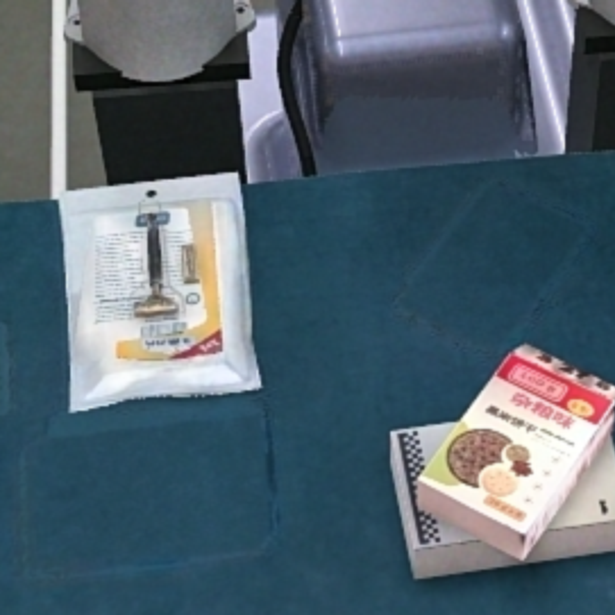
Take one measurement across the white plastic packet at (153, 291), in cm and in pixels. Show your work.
Actual size: about 16.5 cm
Endpoints: (68, 300), (251, 282)
Apparent size = sqrt((251 - 68)^2 + (300 - 282)^2) = 184 px
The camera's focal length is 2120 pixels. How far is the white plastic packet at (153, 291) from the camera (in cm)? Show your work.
Distance = focal length * actual size / apparent size = 2120 * 16.5 / 184 = 190.1 cm
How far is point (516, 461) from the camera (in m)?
1.710
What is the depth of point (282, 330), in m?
1.896
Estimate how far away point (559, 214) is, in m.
1.979
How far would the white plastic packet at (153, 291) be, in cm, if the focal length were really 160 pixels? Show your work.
Distance = focal length * actual size / apparent size = 160 * 16.5 / 184 = 14.3 cm
